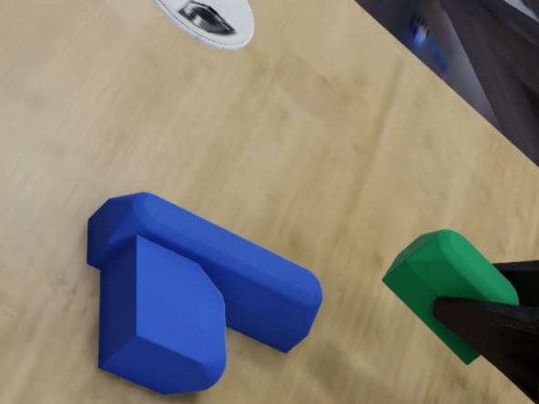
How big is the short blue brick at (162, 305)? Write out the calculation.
Physical span ≈ 7.4 cm
Endpoints: (162, 246), (162, 394)
Span in pixels = 394 - 246 = 148 px
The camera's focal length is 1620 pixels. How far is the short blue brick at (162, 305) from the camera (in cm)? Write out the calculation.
Distance from the camera = focal length * physical span / span in pixels = 1620 * 7.4 / 148 = 81.0 cm
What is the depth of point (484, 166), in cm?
116.0
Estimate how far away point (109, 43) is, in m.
0.94
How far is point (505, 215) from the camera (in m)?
1.14
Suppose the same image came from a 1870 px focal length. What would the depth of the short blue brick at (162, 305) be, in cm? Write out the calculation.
Distance from the camera = focal length * physical span / span in pixels = 1870 * 7.4 / 148 = 93.5 cm
